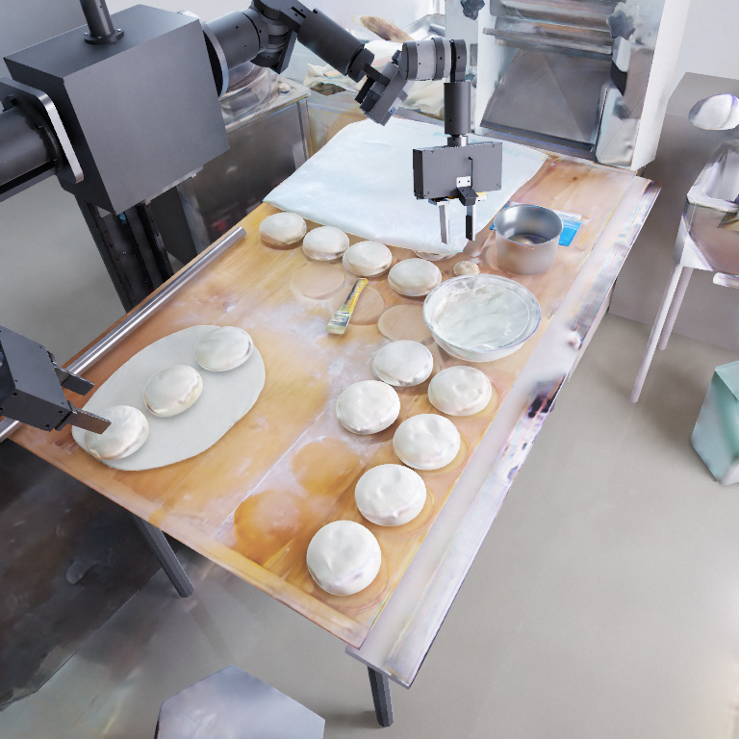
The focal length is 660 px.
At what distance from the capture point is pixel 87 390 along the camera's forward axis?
104.4cm

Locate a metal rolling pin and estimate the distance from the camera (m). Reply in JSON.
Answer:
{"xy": [154, 304], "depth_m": 1.288}

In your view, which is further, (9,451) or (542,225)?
(9,451)

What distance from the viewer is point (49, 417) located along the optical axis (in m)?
0.889

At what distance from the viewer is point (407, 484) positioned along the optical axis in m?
0.948

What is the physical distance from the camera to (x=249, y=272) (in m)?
1.372

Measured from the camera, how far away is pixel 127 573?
69.84 inches

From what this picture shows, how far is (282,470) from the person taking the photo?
1.022 metres

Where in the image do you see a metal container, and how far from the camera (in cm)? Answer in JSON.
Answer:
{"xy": [523, 224], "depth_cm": 136.2}

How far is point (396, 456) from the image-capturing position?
1.025 metres

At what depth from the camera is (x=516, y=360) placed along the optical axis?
115.1 centimetres

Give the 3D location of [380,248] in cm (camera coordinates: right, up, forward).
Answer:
(2.3, 24.8, 134.8)

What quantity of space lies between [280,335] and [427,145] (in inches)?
27.25

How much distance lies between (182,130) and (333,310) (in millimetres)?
436

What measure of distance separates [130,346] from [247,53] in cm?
63.5

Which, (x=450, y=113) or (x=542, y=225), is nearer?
(x=450, y=113)

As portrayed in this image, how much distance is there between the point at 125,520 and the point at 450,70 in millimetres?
1482

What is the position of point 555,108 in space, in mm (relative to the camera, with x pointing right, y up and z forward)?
(467, 655, 1648)

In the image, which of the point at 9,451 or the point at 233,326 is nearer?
the point at 233,326
